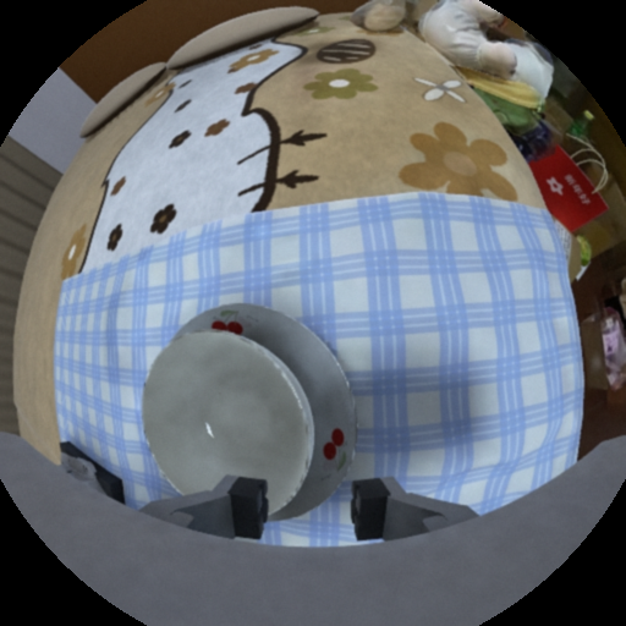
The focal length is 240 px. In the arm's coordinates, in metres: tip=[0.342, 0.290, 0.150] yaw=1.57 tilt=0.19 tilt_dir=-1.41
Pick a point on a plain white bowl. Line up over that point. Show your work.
Plain white bowl: at (247, 410)
Spot straight below the gripper: (337, 427)
Offset right in the picture ≈ -0.075 m
Offset up in the picture ≈ 0.007 m
Picture right, in the arm's axes = (cos(yaw), sin(yaw)) = (cos(1.57), sin(1.57)) = (0.001, 1.000)
Picture up, in the arm's axes = (-sin(yaw), cos(yaw)) = (-1.000, 0.001)
Move = offset right × picture right + offset up × picture up = -0.075 × (0.001, 1.000) + 0.007 × (-1.000, 0.001) = (-0.007, -0.075) m
Goal = tip + move = (0.342, 0.290) + (-0.007, -0.075) = (0.335, 0.215) m
Distance to move = √((-0.007)² + (-0.075)²) = 0.075 m
Lined up already (within 0.02 m)? 0.075 ≥ 0.02, so no
